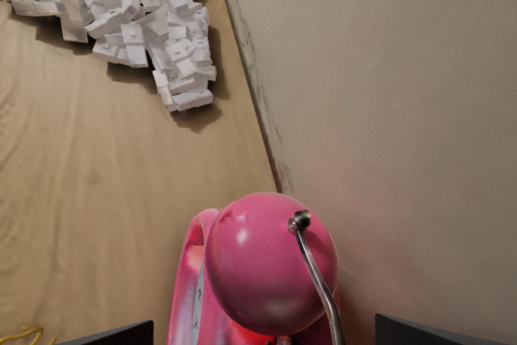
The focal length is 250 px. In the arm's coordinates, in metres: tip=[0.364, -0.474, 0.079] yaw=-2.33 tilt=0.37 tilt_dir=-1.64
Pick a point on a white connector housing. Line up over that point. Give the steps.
White connector housing: at (104, 48)
Going straight down, the gripper lands at: (233, 288)
Gap right in the picture ≈ -0.096 m
Gap up in the picture ≈ 0.156 m
Picture right, in the arm's axes = (cos(yaw), sin(yaw)) = (cos(-2.33), sin(-2.33)) = (-0.688, -0.725)
Picture up, in the arm's axes = (-sin(yaw), cos(yaw)) = (0.725, -0.688)
Move = gap right × picture right + gap up × picture up = -0.096 × (-0.688, -0.725) + 0.156 × (0.725, -0.688) = (0.179, -0.038) m
Target = tip + move = (0.364, -0.474) + (0.179, -0.038) = (0.543, -0.512) m
Distance to move = √(0.179² + (-0.038)²) = 0.183 m
Lined up to begin with (within 0.02 m)? 0.183 ≥ 0.02, so no
